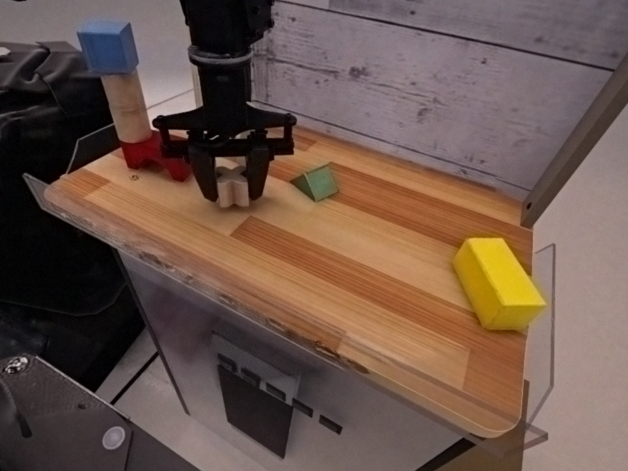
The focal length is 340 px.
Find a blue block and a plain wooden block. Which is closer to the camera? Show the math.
Blue block: pixel (115, 46), depth: about 24.8 cm
Plain wooden block: pixel (129, 91), depth: about 27.2 cm
Comparison: 24.8 < 27.2
Answer: blue block
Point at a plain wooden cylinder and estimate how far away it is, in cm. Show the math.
Pixel: (140, 132)
Opposite edges: (115, 125), (148, 118)
Apparent size = sqrt((148 - 115)^2 + (125 - 118)^2) = 34 px
Physical size: about 2.8 cm
Distance = focal length * physical size / apparent size = 340 * 2.8 / 34 = 28.0 cm
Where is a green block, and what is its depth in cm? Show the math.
Pixel: (322, 177)
Opposite edges: (301, 191), (333, 177)
Apparent size = sqrt((333 - 301)^2 + (191 - 177)^2) = 35 px
Physical size: about 3.3 cm
Distance = focal length * physical size / apparent size = 340 * 3.3 / 35 = 32.1 cm
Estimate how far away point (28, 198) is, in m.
0.41
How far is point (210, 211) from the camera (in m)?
0.29
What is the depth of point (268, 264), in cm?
25.6
